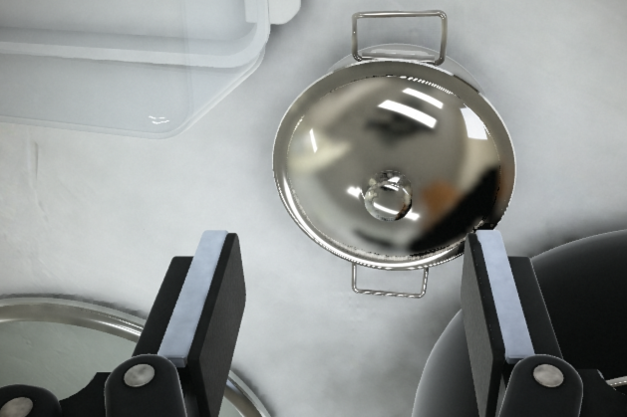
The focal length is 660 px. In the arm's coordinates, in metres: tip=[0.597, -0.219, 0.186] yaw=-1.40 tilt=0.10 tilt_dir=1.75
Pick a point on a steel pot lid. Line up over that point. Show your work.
Steel pot lid: at (384, 192)
Where the gripper would land: (386, 99)
Error right in the image: about 0.001 m
Error up in the image: about -0.031 m
Image right, in the arm's axes = (cos(yaw), sin(yaw)) = (cos(-1.40), sin(-1.40)) = (0.170, -0.985)
Image up, in the arm's axes = (-sin(yaw), cos(yaw)) = (0.985, 0.170)
Move = error right * image right + error up * image up = 0.001 * (0.170, -0.985) + (-0.031) * (0.985, 0.170) = (-0.030, -0.006) m
Goal = tip + move = (0.597, -0.219) + (-0.030, -0.006) = (0.567, -0.225) m
Distance to move = sqrt((-0.030)^2 + (-0.006)^2) = 0.031 m
Lined up before moving (within 0.02 m)? 0.031 >= 0.02, so no
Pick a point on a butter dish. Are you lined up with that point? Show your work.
Butter dish: at (286, 3)
Where the gripper would land: (386, 99)
Error right in the image: about -0.040 m
Error up in the image: about 0.024 m
Image right, in the arm's axes = (cos(yaw), sin(yaw)) = (cos(-1.40), sin(-1.40)) = (0.170, -0.985)
Image up, in the arm's axes = (-sin(yaw), cos(yaw)) = (0.985, 0.170)
Move = error right * image right + error up * image up = -0.040 * (0.170, -0.985) + 0.024 * (0.985, 0.170) = (0.017, 0.043) m
Goal = tip + move = (0.597, -0.219) + (0.017, 0.043) = (0.614, -0.176) m
Distance to move = sqrt(0.017^2 + 0.043^2) = 0.046 m
Lined up (within 0.02 m)? 0.046 >= 0.02, so no
